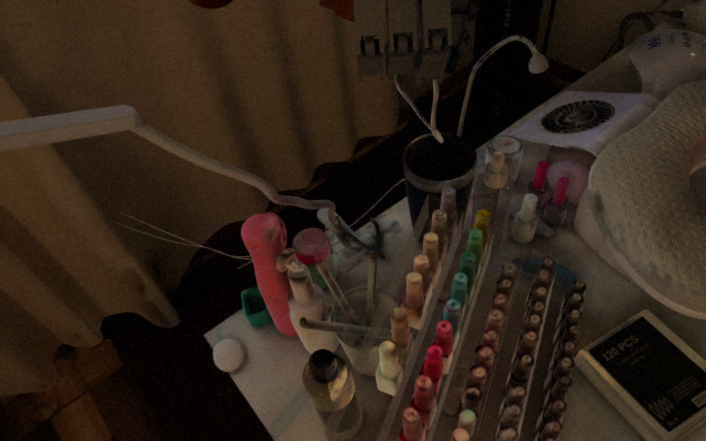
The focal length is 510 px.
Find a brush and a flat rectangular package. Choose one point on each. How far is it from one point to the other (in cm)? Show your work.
Brush: at (313, 326), depth: about 54.0 cm
Flat rectangular package: at (654, 385), depth: about 57.0 cm
Offset across the image: about 38.3 cm
Depth offset = 57.0 - 54.0 = 3.0 cm
Total distance = sqrt(offset across the image^2 + depth offset^2) = sqrt(38.3^2 + 3.0^2) = 38.4 cm
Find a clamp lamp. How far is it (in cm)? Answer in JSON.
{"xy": [85, 126], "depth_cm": 43.8}
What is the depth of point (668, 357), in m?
0.587
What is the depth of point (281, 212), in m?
1.871
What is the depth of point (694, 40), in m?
0.842
